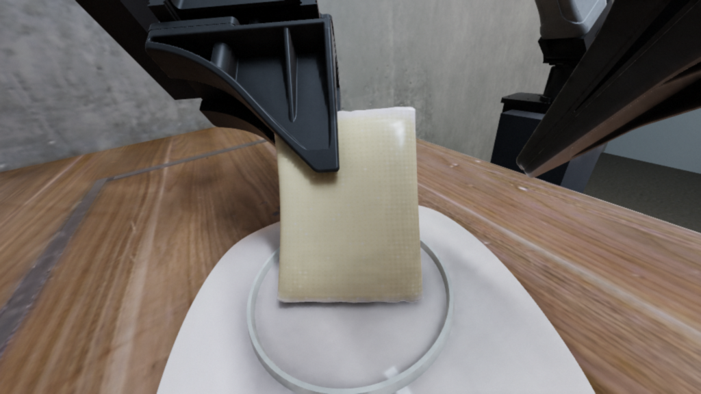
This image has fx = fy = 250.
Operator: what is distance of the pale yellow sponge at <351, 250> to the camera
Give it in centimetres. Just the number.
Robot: 13.0
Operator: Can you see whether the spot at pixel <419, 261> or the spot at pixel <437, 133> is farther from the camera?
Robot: spot at pixel <437, 133>
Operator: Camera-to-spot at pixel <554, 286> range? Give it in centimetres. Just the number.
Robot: 16.6
